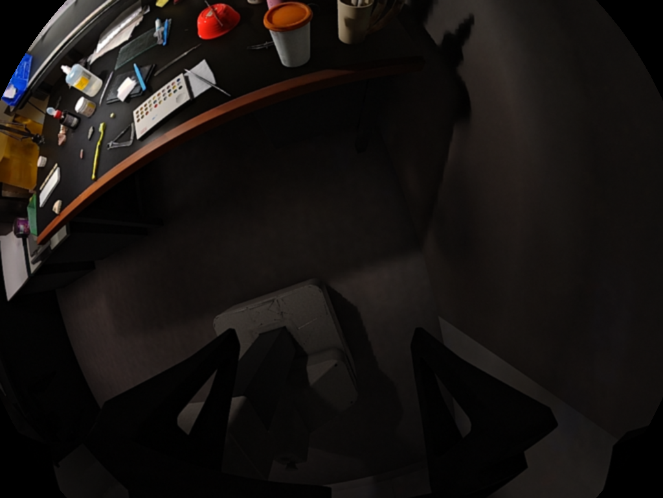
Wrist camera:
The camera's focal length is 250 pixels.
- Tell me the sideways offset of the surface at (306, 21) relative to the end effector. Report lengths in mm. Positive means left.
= 35
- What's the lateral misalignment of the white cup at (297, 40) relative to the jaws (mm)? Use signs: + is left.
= 54
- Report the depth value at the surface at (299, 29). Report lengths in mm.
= 292
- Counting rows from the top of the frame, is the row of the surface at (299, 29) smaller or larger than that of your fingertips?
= smaller
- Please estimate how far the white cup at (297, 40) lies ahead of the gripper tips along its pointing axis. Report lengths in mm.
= 363
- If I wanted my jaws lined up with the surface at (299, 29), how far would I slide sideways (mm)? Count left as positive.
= 48
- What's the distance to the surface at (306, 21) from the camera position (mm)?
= 279
